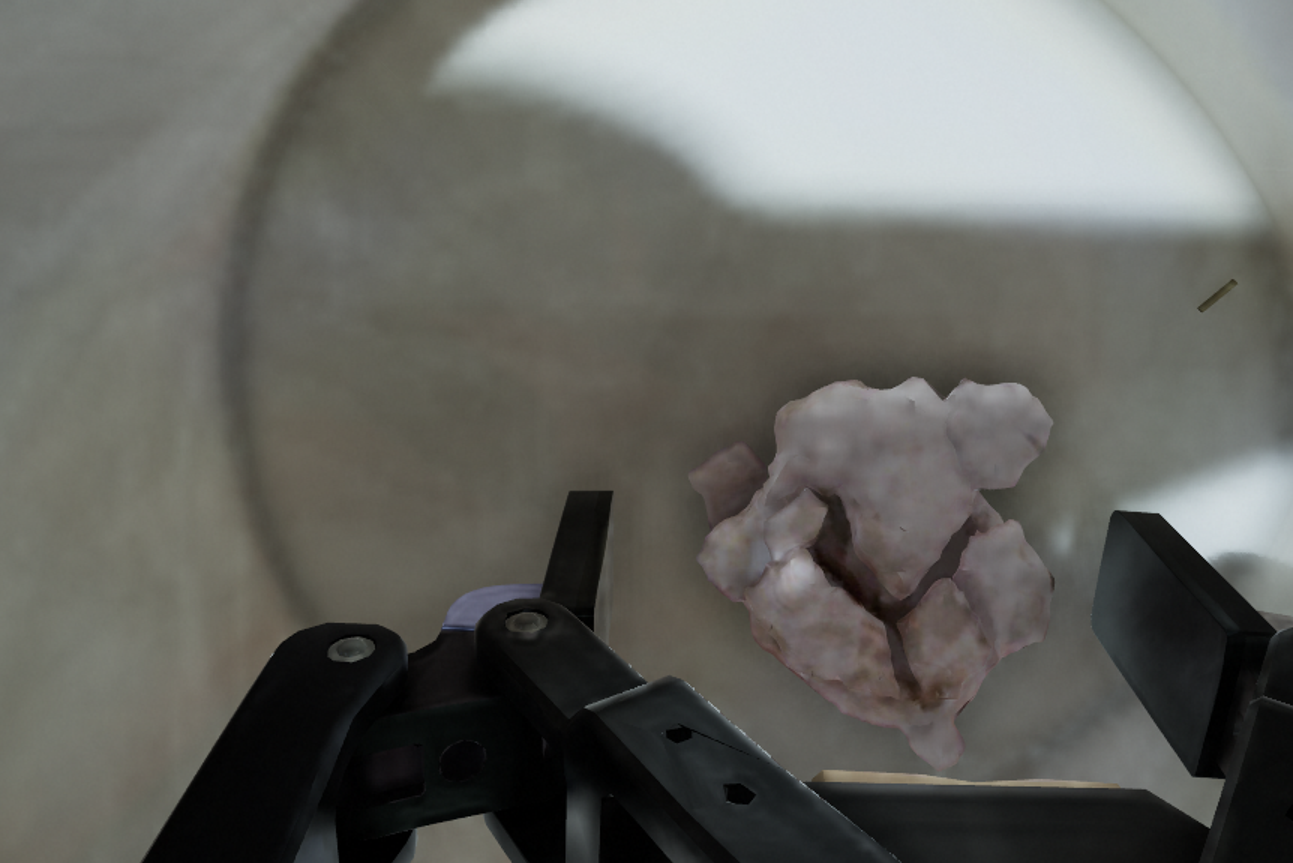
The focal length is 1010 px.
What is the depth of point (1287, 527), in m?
0.173
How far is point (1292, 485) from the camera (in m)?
0.172
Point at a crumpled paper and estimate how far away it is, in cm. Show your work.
Location: (909, 592)
Edge pixels: (706, 576), (1049, 572)
Size in pixels = sqrt((1049 - 706)^2 + (576 - 572)^2) = 343 px
Physical size: about 5.2 cm
Distance = focal length * physical size / size in pixels = 1010 * 5.2 / 343 = 15.3 cm
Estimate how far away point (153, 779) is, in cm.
13.8
